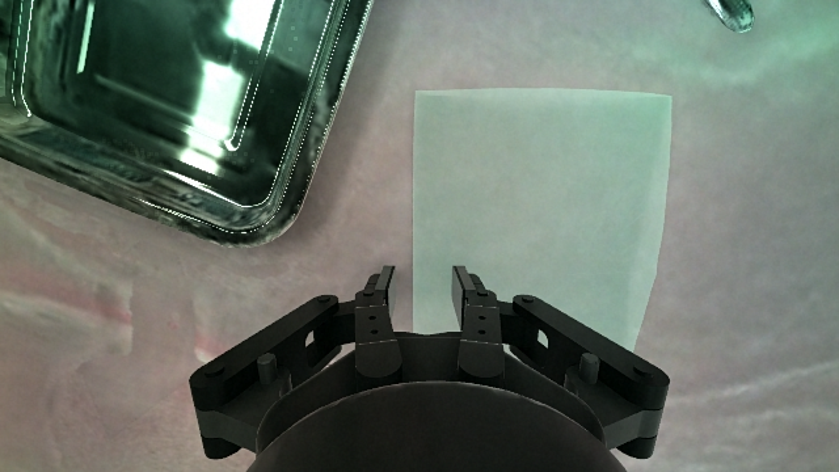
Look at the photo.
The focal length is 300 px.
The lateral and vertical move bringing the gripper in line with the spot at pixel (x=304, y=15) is sixty-two millimetres to the left and one hundred forty-three millimetres up.
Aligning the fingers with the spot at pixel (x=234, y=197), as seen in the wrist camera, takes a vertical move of forty-nine millimetres up.
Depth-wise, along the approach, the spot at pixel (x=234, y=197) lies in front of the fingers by seventeen millimetres.
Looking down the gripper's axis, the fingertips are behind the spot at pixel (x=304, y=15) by eighteen millimetres.
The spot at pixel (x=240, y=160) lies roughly one hundred twenty-eight millimetres from the fingertips.
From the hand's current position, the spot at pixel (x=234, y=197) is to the left.
